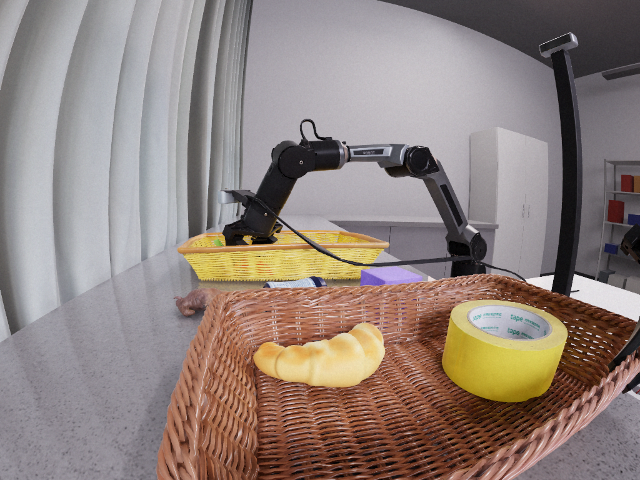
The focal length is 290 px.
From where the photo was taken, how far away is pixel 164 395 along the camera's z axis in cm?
18.9

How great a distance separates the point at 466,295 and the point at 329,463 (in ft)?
0.834

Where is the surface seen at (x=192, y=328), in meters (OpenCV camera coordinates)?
(-0.154, 0.107, 0.318)

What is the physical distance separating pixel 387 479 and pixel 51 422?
9.26 inches

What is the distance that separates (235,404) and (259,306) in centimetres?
11.9

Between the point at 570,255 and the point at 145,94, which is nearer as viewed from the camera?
the point at 570,255

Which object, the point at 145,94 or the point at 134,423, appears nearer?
the point at 134,423

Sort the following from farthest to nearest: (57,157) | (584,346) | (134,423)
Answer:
(57,157), (584,346), (134,423)

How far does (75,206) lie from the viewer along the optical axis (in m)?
0.371

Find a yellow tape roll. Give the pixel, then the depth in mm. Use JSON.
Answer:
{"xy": [519, 347], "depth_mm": 160}

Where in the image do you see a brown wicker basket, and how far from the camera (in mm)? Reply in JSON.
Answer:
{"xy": [215, 421], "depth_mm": 121}

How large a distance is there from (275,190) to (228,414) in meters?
0.405

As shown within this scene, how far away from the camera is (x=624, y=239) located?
13.8 cm

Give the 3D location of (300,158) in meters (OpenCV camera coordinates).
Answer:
(-0.032, -0.138, 0.479)

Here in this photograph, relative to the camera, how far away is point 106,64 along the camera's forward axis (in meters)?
0.364

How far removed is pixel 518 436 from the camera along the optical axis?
0.424 ft

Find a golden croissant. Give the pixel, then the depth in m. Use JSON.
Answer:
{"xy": [334, 356], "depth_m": 0.189}

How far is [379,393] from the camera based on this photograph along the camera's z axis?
0.199 m

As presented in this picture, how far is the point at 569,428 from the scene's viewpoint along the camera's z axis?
0.070 m

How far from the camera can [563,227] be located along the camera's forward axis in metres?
0.389
